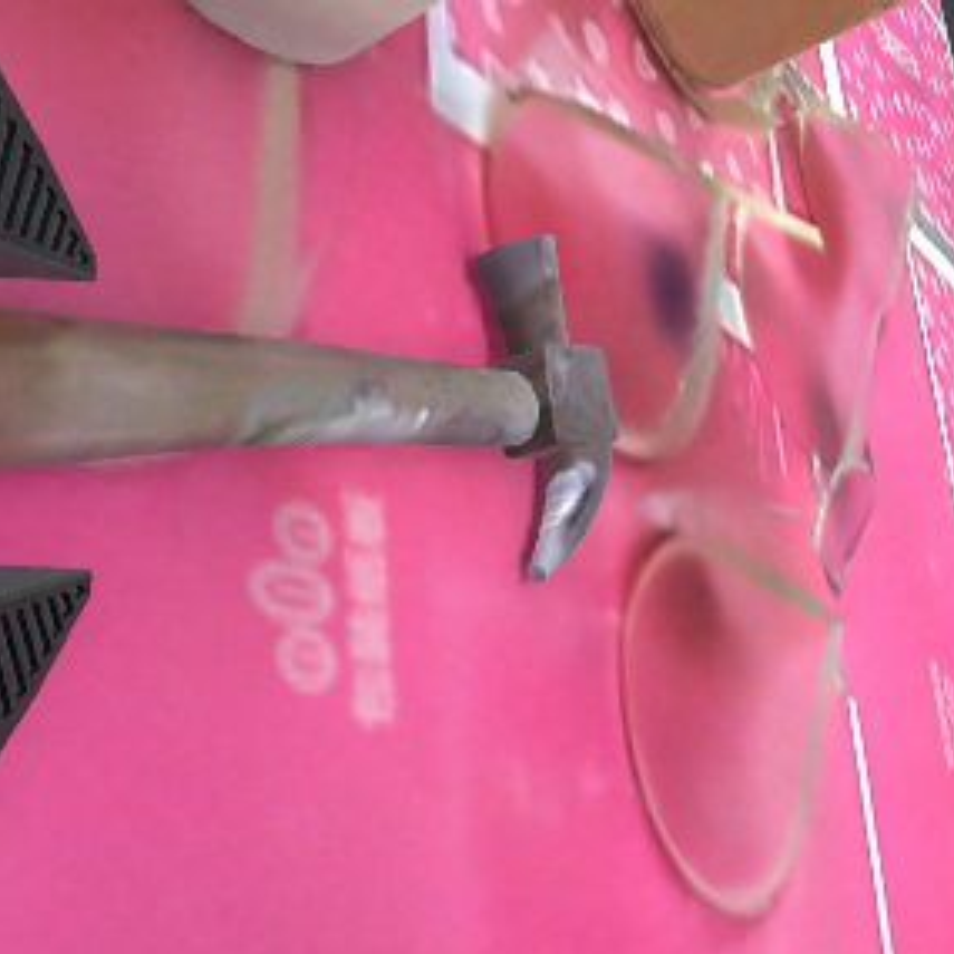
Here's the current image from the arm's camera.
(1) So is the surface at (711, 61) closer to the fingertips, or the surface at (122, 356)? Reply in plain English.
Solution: For the surface at (711, 61) versus the surface at (122, 356), the item nearer the tool tip is the surface at (122, 356).
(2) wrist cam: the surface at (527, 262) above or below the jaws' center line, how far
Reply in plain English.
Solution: The gripper's vertical error to the surface at (527, 262), expressed in its own frame, is 4.9 cm up.
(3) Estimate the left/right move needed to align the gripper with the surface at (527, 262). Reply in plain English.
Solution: The arm's lateral step to align the jaws with the surface at (527, 262) is 8.0 cm right.
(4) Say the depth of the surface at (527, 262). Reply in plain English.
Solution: In camera coordinates, the surface at (527, 262) has a depth of 35.0 cm.
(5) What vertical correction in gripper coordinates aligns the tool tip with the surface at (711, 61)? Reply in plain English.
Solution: The up/down move of the end effector in its own frame that lines it up with the surface at (711, 61) is 16.4 cm up.
